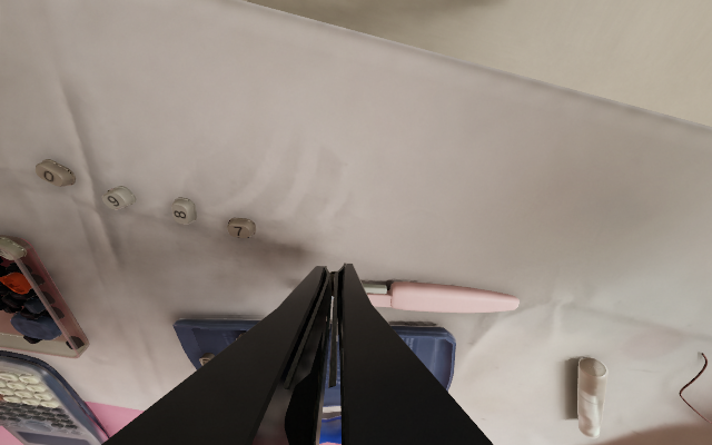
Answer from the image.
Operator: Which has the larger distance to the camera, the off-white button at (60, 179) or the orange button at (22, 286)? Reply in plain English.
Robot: The orange button, it's more distant.
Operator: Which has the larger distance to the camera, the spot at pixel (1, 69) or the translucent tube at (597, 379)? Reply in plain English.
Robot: The translucent tube at (597, 379), it's more distant.
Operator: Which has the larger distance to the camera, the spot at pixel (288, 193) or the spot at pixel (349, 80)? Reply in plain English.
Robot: The spot at pixel (288, 193), it's more distant.
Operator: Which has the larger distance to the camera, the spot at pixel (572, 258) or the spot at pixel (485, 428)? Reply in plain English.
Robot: The spot at pixel (485, 428), it's more distant.
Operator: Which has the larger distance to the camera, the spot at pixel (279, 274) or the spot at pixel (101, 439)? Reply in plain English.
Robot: The spot at pixel (101, 439), it's more distant.
